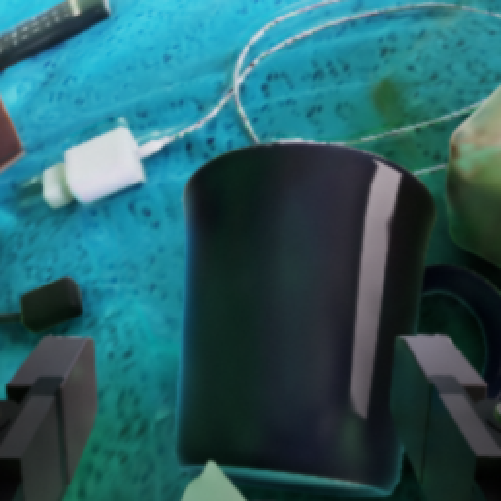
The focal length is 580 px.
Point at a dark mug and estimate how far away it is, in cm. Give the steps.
Pixel: (348, 220)
Edge pixels: (343, 496), (357, 147)
Span in the image = √((357 − 343)² + (496 − 147)²) = 349 px
Physical span ≈ 11.3 cm
Distance from the camera = focal length × physical span ÷ span in the image = 580 × 11.3 ÷ 349 = 18.8 cm
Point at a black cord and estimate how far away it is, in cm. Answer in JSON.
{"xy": [65, 290], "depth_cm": 29.8}
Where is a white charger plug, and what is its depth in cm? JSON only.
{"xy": [107, 156], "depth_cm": 34.1}
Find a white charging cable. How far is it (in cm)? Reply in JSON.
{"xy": [154, 144], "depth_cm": 35.0}
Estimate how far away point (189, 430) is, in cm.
17.6
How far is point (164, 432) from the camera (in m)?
0.247
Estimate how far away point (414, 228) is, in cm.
19.8
